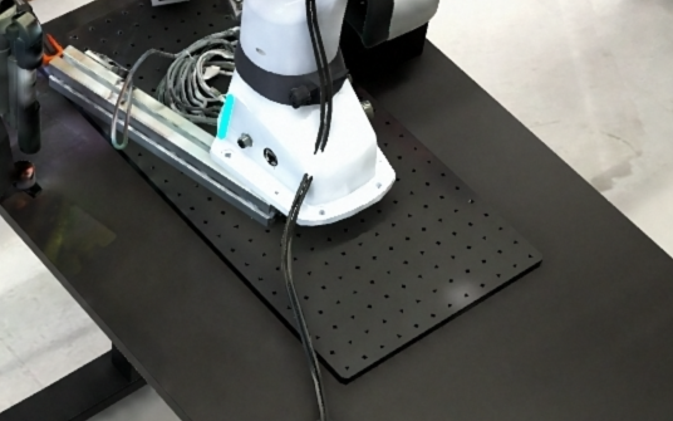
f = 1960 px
the point at (x=139, y=417) or the point at (x=97, y=117) nearer to camera
The point at (x=97, y=117)

Which of the point at (x=401, y=416) or the point at (x=118, y=399) is the shorter distance from the camera?
The point at (x=401, y=416)

What's the distance to the point at (x=367, y=215) from the camera position? No need to be exact.
About 2.3 m

Could you estimate how far the point at (x=482, y=251) is from the camera? No need to be exact.
About 2.2 m

